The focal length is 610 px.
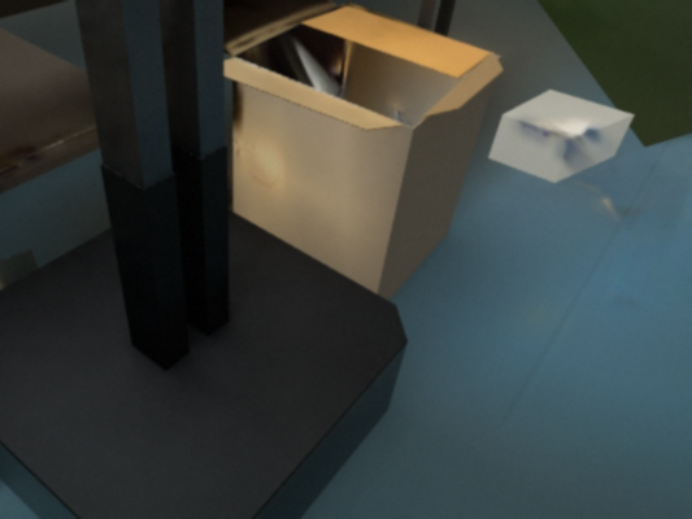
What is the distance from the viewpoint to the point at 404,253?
1.393 m

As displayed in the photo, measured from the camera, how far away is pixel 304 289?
3.673 ft

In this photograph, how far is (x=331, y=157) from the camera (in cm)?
120.9

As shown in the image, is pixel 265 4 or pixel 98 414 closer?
pixel 98 414

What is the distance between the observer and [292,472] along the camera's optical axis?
2.783 ft

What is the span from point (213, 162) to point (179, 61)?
0.465ft

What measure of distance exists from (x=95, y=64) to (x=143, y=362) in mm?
487

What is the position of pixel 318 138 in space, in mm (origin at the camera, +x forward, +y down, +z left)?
(1201, -241, 54)

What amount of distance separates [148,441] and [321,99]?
0.653 m

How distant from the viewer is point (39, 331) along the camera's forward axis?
97.3 cm

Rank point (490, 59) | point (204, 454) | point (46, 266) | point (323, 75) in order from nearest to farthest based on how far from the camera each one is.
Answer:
point (204, 454), point (46, 266), point (490, 59), point (323, 75)

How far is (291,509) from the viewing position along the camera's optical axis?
93.3 centimetres

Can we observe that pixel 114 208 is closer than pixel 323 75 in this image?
Yes

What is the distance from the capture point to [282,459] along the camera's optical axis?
86.0 cm

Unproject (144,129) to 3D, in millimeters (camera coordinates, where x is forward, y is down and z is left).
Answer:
(674, -147, 227)

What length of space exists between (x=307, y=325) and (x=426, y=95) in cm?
73.9

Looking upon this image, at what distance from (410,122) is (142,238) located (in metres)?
0.964

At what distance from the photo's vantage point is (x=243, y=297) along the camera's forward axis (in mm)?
1086

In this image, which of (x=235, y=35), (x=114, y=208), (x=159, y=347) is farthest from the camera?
(x=235, y=35)

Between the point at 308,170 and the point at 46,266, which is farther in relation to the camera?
the point at 308,170

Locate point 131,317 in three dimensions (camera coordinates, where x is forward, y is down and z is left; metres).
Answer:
(0.920, 0.089, 0.329)

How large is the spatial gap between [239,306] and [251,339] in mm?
78

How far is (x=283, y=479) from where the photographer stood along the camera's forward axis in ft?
2.751
